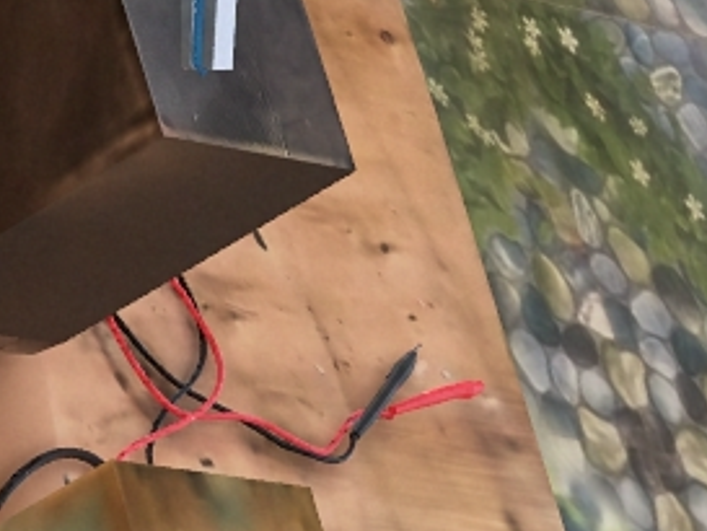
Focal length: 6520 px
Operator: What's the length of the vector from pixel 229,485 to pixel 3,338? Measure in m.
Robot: The distance is about 0.30 meters.
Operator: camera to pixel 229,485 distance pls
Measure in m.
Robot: Maybe 3.07 meters.
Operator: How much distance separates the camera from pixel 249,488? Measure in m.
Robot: It's about 3.09 meters away.
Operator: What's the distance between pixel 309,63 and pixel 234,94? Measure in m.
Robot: ~0.08 meters
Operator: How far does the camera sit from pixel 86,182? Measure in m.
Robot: 3.14 meters, roughly.
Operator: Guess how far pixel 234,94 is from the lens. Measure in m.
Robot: 3.18 meters from the camera.
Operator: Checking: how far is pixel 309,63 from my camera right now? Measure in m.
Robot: Approximately 3.25 meters.
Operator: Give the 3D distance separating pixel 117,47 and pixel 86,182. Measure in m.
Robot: Around 0.07 meters.
